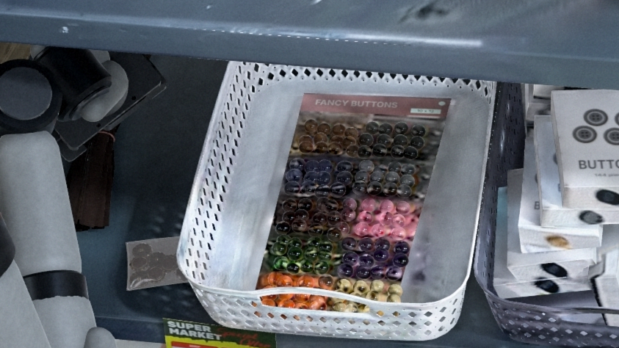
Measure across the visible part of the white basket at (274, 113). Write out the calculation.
True size: about 26.4 cm
Edge pixels: (191, 192), (478, 214)
Size in pixels = sqrt((478 - 191)^2 + (214 - 192)^2) = 288 px
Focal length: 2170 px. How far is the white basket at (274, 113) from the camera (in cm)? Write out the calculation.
Distance = focal length * true size / size in pixels = 2170 * 26.4 / 288 = 198.9 cm
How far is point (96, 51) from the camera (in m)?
1.87
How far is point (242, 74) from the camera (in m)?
2.08
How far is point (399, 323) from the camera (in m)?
1.91
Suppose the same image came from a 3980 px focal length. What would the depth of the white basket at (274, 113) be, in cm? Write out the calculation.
Distance = focal length * true size / size in pixels = 3980 * 26.4 / 288 = 364.8 cm
